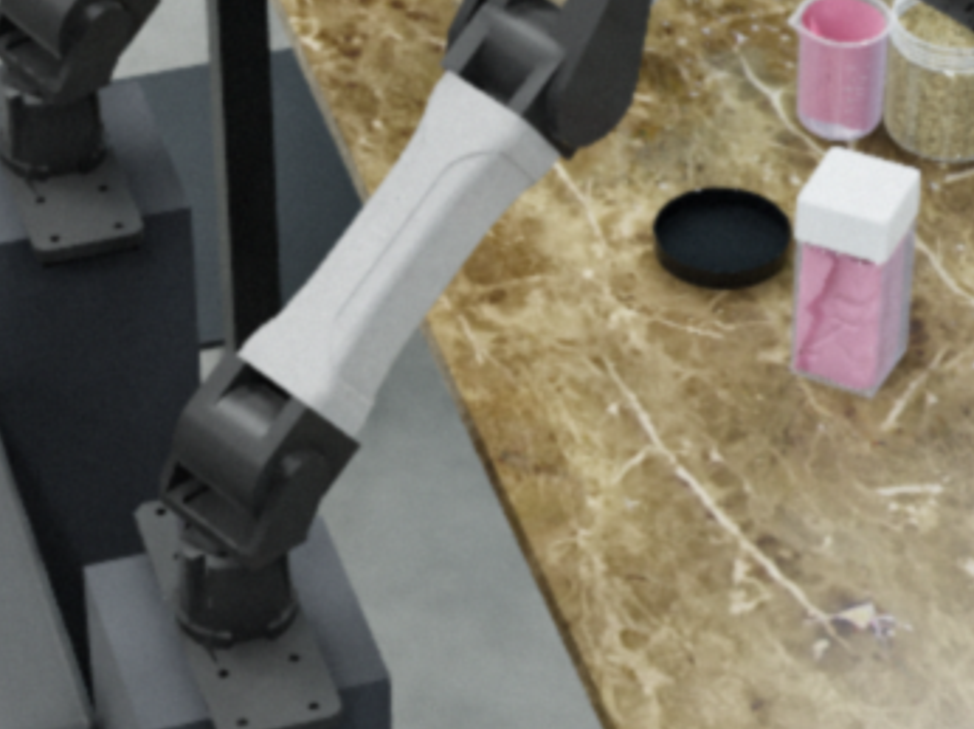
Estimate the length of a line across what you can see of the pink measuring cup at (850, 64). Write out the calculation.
Actual size ≈ 5.7 cm
Endpoints: (797, 64), (886, 64)
Size in the image = 886 - 797 = 89 px
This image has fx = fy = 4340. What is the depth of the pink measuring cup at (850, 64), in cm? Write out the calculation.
Distance = focal length · actual size / size in the image = 4340 · 5.7 / 89 = 278.0 cm
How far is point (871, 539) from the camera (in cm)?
249.1
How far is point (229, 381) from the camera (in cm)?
235.1
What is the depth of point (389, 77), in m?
2.830
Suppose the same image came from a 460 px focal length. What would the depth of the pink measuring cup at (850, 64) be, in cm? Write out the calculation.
Distance = focal length · actual size / size in the image = 460 · 5.7 / 89 = 29.5 cm
